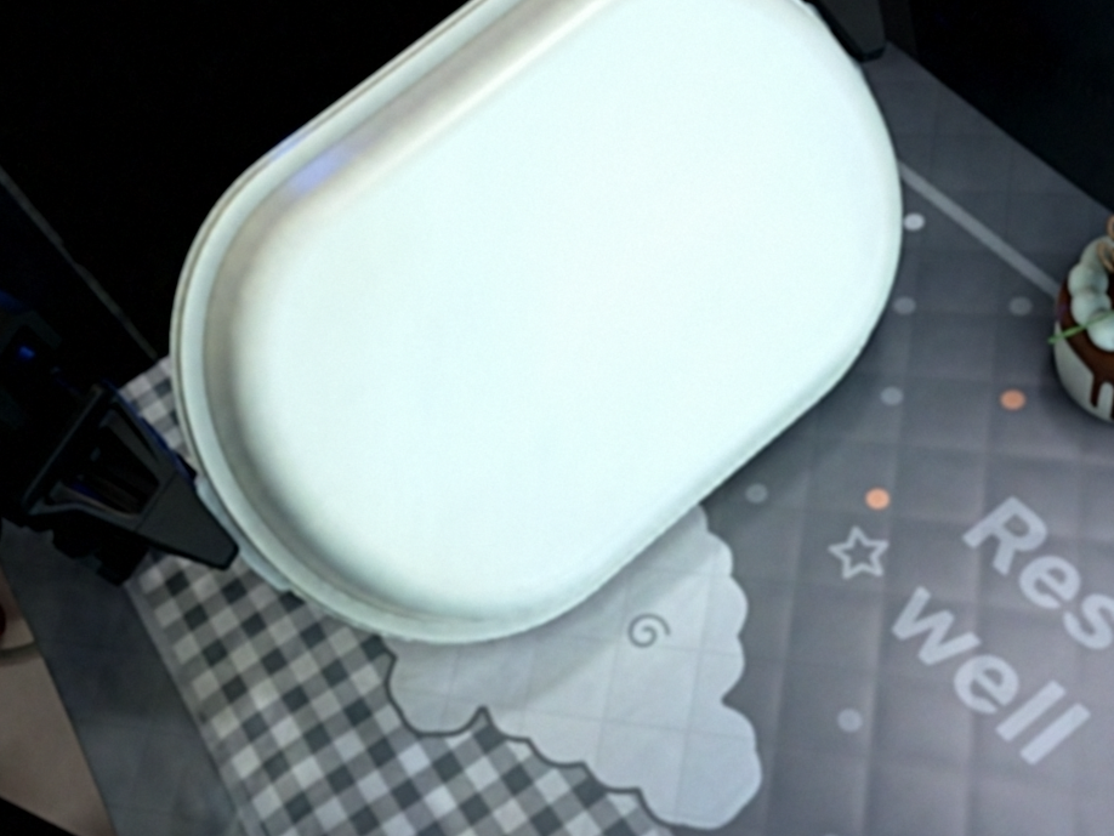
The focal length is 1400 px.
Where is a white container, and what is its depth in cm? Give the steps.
Location: (384, 422)
Opposite edges: (372, 76), (695, 504)
Size in the image = sqrt((695 - 372)^2 + (504 - 76)^2) = 536 px
True size: about 20.1 cm
Distance from the camera = focal length * true size / size in the image = 1400 * 20.1 / 536 = 52.5 cm
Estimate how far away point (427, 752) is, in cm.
55.5
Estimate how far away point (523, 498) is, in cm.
50.7
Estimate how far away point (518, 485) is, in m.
0.506
